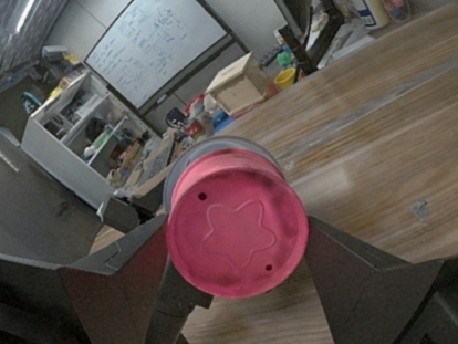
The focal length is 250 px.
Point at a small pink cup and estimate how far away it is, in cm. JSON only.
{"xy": [222, 190], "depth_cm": 10.0}
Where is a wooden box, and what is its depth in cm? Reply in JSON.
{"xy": [241, 86], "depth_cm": 67.8}
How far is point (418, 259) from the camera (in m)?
0.18
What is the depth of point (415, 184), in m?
0.22
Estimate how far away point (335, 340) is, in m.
0.07
